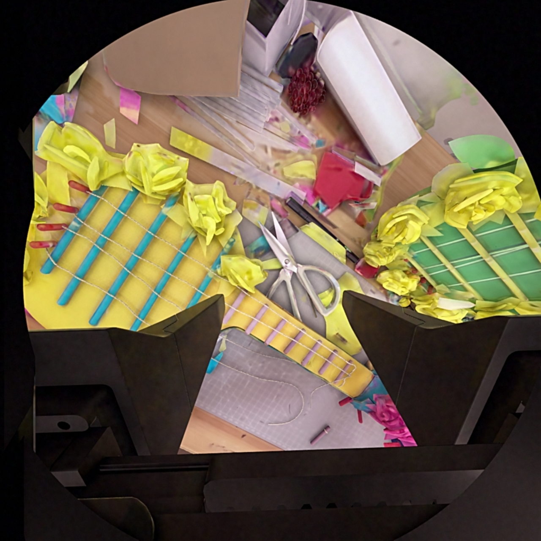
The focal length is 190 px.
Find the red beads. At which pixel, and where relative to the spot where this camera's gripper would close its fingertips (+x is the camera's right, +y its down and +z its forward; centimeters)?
(304,87), offset (3.7, -26.0, 13.6)

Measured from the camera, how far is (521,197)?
0.520 ft

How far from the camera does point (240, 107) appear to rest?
9.57 inches

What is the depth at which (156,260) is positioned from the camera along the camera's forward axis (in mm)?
216

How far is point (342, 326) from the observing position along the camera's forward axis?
0.974ft

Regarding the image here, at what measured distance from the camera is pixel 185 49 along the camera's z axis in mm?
179

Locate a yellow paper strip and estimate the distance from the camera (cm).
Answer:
(328,241), 27.5 cm

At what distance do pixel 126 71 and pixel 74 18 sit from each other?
0.324m

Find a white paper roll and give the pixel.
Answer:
(347,65)

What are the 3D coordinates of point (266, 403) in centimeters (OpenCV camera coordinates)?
(-0.7, 20.4, 29.5)

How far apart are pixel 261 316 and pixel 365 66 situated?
31.9 cm

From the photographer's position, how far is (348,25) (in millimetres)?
213

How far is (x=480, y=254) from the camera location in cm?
20.3

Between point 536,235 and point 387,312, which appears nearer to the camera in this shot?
point 387,312

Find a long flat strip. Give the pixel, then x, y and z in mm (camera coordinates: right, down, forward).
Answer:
[187, 145], at (-106, -159, 243)

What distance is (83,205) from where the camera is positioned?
190 millimetres

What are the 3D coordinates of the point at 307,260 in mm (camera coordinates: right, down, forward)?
(54, -14, 283)

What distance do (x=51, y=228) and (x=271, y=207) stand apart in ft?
0.749

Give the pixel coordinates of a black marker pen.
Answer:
(356, 258)

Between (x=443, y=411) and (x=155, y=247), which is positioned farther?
(x=155, y=247)

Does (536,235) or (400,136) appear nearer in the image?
(536,235)

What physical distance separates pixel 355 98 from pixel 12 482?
0.342 meters
